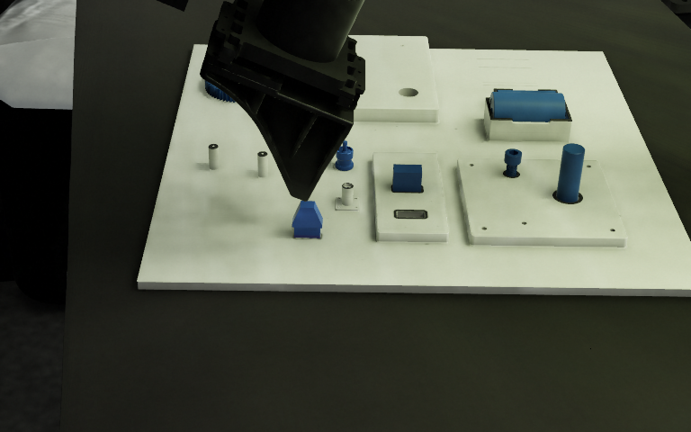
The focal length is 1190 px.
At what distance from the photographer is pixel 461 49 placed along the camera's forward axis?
1117mm

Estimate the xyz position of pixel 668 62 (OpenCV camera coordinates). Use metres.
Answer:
(0.304, -0.144, 1.120)

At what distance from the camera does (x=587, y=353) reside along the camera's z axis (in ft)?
2.449

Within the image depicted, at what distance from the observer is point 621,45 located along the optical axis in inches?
45.33

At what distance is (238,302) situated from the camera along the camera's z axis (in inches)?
30.83

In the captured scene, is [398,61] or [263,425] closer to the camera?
[263,425]

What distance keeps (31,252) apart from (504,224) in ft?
4.604

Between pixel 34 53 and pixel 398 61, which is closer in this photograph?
pixel 398 61

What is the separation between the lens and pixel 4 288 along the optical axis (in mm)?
2232

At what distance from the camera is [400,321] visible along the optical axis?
0.770 meters

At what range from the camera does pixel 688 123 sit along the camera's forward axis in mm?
1015

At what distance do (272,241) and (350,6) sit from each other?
0.621 ft

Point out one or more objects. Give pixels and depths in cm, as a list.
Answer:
- large blue cylinder [554, 103]: 95.8 cm
- blue rectangular block [401, 177]: 87.2 cm
- small blue stepped cylinder [346, 153]: 91.2 cm

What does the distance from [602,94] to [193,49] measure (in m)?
0.374

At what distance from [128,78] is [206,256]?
307mm

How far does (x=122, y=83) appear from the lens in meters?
1.056

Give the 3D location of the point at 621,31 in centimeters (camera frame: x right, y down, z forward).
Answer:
(27.3, -18.3, 118.1)

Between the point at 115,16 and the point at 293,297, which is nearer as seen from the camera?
the point at 293,297
